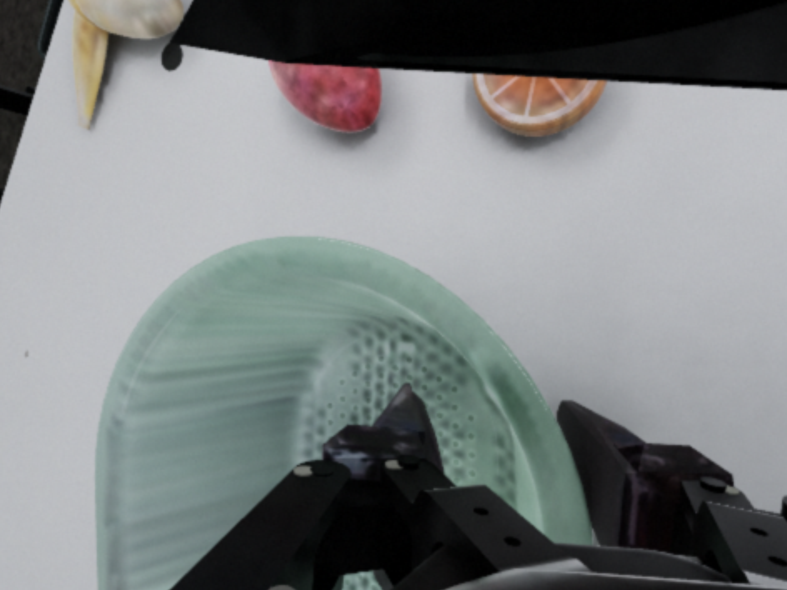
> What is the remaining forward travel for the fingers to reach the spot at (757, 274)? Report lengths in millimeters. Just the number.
9
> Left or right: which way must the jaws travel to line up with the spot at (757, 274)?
right
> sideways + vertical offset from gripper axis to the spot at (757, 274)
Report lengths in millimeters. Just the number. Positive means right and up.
(110, 53)
